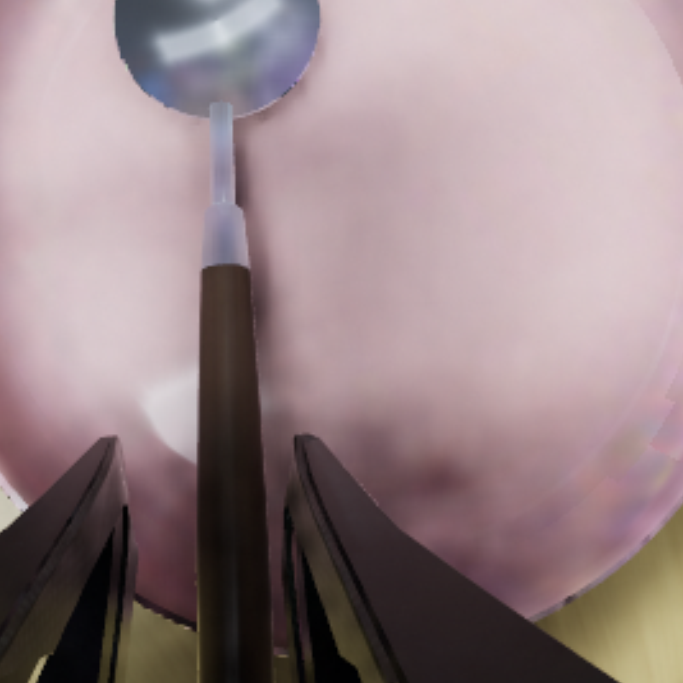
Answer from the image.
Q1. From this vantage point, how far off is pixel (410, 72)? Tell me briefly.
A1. Close to 0.136 m.

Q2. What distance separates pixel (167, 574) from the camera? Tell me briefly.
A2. Pixel (167, 574) sits about 0.112 m away.

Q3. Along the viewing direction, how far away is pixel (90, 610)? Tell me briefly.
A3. Approximately 0.080 m.

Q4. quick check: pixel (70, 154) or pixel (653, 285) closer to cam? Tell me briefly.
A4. Pixel (70, 154).

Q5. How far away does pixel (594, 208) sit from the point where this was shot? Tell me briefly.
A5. 0.145 m, roughly.

